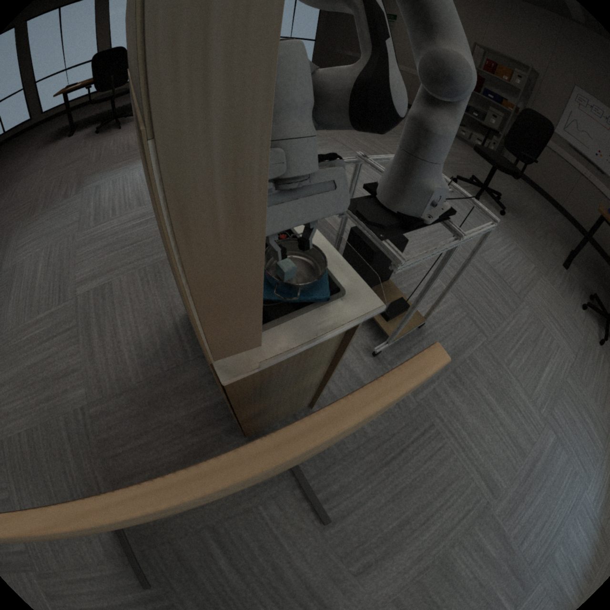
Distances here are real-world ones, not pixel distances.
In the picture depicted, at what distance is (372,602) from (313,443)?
1.078 metres

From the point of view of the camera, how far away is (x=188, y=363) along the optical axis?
1.037m

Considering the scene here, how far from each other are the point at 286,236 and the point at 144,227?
1386 millimetres

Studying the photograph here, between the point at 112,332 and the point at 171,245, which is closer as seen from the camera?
the point at 171,245

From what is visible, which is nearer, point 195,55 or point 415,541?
point 195,55

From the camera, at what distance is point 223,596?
53.9 cm

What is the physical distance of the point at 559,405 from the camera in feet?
3.552

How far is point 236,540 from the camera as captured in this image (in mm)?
681

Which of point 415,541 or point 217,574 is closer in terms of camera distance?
point 217,574

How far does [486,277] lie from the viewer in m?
1.597

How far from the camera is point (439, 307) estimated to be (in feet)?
4.518

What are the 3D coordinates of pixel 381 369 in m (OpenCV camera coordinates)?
(0.321, 0.271, 1.130)

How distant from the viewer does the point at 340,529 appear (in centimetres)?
74.1

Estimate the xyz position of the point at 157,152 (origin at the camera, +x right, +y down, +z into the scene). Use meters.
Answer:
(-0.083, -0.087, 0.128)

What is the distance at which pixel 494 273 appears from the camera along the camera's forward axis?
5.368 ft

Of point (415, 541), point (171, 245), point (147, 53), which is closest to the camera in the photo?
point (147, 53)

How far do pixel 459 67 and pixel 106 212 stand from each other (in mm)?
2059

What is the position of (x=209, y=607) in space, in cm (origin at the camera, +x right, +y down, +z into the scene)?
(-31.6, 100.7, 50.0)

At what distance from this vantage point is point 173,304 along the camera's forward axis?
1.188 meters

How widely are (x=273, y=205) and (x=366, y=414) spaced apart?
0.894ft

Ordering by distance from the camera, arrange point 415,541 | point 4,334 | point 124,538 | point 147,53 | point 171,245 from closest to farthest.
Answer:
point 147,53 → point 171,245 → point 124,538 → point 415,541 → point 4,334

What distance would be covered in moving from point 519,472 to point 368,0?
1621mm

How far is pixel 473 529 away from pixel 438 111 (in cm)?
138.9
